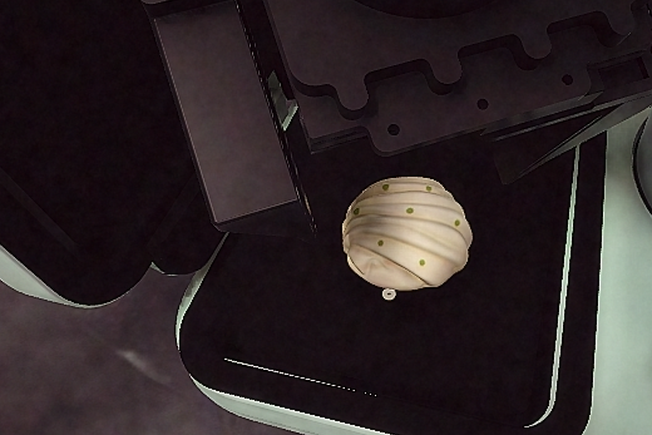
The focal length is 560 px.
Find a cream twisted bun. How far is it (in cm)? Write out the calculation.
Pixel: (390, 225)
Edges: (343, 251), (465, 218)
Apparent span = √((465 - 343)² + (251 - 218)²) = 126 px
Real span ≈ 5.4 cm
Distance = focal length · real span / apparent span = 560 · 5.4 / 126 = 24.0 cm
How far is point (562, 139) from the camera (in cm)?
16.9
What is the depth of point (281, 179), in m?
0.130
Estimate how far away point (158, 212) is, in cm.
22.5
